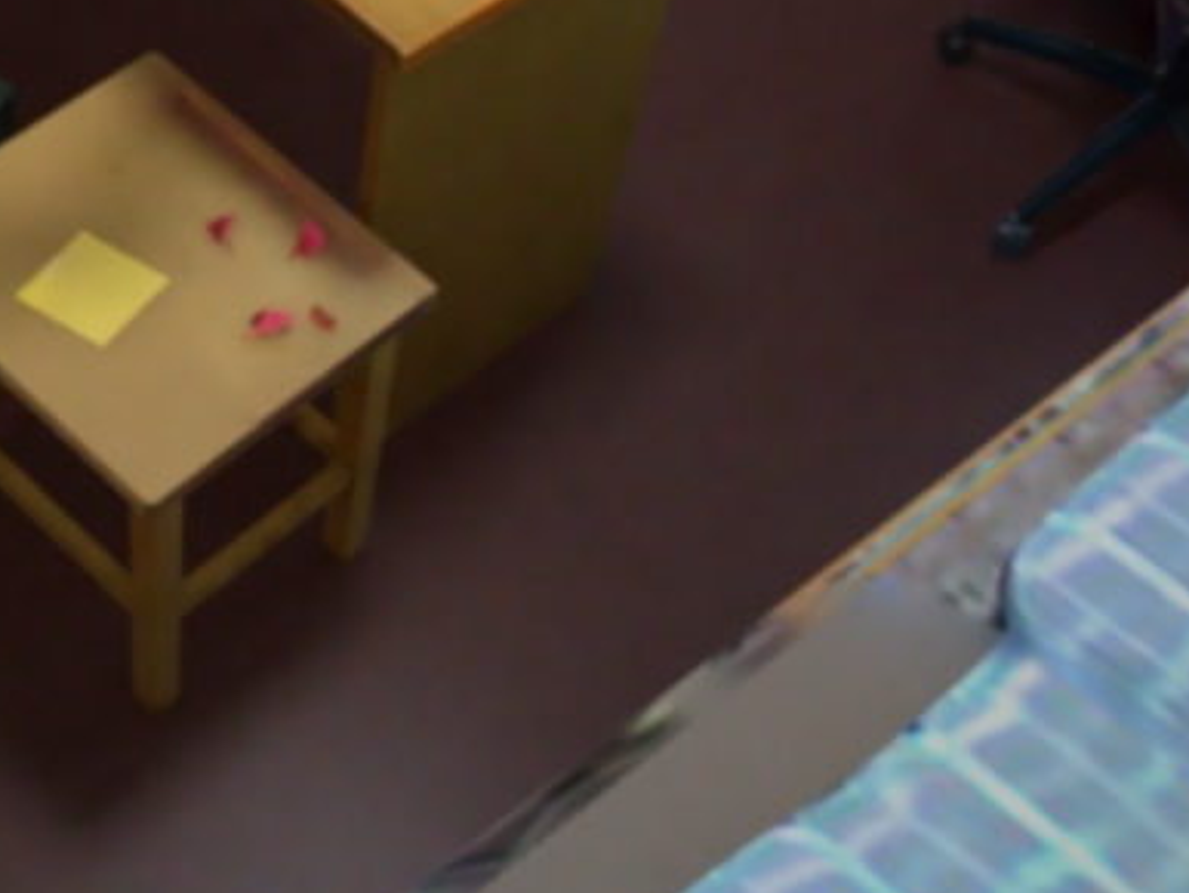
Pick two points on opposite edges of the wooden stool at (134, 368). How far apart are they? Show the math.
True size ≈ 46.4 cm
Edges: (9, 495), (315, 185)
Size in the image = √((315 − 9)² + (495 − 185)²) = 436 px
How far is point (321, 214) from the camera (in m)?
2.066
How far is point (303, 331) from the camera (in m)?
1.988
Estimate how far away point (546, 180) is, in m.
2.340
